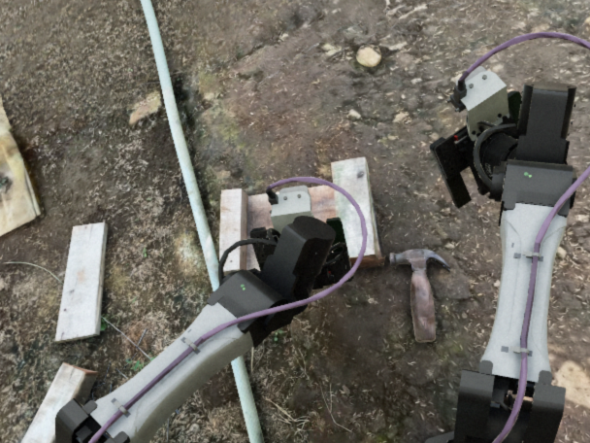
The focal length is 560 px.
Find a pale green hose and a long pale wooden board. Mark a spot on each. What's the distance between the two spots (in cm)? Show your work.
Pale green hose: at (196, 200), depth ≈ 116.5 cm
Long pale wooden board: at (82, 318), depth ≈ 114.0 cm
Difference in the image plane ≈ 33.1 cm
Depth difference = 116.5 − 114.0 = 2.5 cm
Straight-line distance = √(difference in the image plane² + depth difference²) = √(33.1² + 2.5²) = 33.2 cm
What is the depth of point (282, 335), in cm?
106.6
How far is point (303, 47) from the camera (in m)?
1.289
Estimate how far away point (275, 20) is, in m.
1.307
